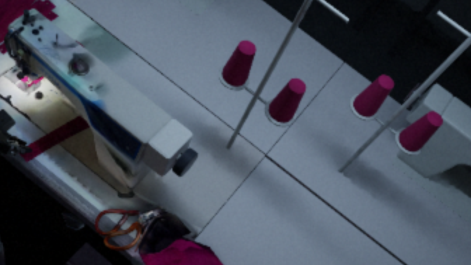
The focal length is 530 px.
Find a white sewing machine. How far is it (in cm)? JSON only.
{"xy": [143, 131], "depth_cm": 125.5}
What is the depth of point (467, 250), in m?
1.638
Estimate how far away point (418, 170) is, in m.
1.707
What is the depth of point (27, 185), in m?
2.104
